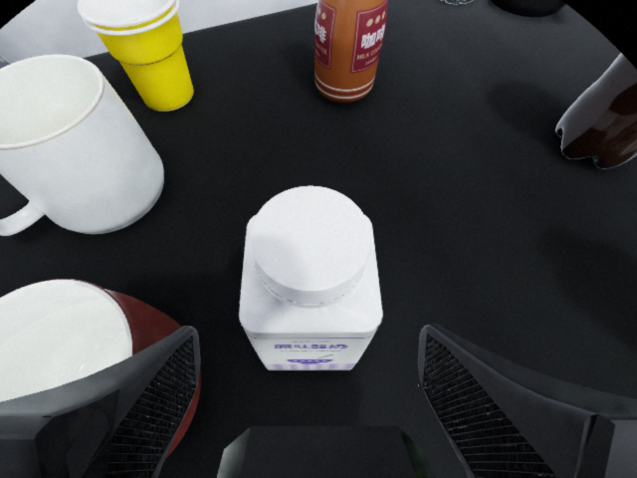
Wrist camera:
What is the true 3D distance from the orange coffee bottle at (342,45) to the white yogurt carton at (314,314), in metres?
Close to 0.236 metres.
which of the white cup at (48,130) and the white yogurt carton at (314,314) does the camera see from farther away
Looks like the white cup.
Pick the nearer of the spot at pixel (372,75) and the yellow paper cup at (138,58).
The closer one is the yellow paper cup at (138,58).
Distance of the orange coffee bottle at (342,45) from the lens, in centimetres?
It's roughly 26.5 centimetres from the lens.
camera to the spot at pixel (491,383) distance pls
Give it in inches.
Maybe 3.2 inches.
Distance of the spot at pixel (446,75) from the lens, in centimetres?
It's about 34.8 centimetres away.
